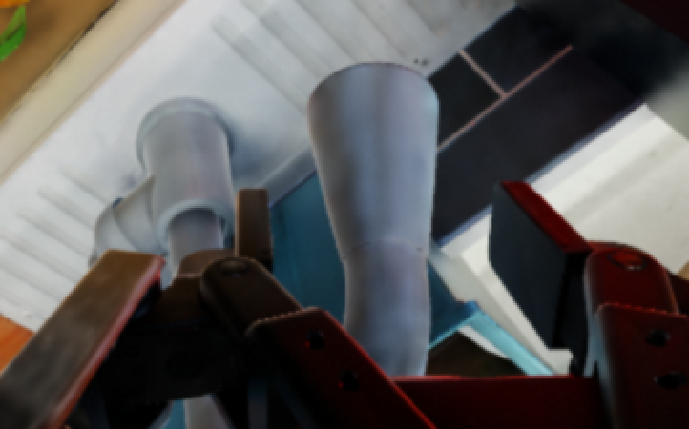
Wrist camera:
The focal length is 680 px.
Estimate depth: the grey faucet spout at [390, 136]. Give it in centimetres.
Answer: 17.7 cm
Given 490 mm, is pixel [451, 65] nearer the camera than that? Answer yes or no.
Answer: yes
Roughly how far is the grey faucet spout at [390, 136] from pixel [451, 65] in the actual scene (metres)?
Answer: 0.181 m
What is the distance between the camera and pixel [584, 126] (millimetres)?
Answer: 278 mm
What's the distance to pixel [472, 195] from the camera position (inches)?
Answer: 11.5 in
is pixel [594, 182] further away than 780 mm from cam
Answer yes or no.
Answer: yes
